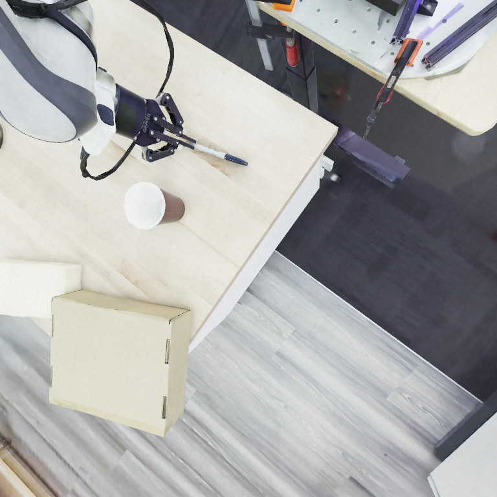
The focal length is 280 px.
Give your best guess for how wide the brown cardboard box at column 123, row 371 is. approx. 31.6 centimetres
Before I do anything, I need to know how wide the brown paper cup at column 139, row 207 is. approx. 11.4 centimetres
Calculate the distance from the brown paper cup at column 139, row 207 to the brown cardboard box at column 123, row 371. approx. 34.7 centimetres
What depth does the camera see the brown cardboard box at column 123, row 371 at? approx. 58.3 centimetres
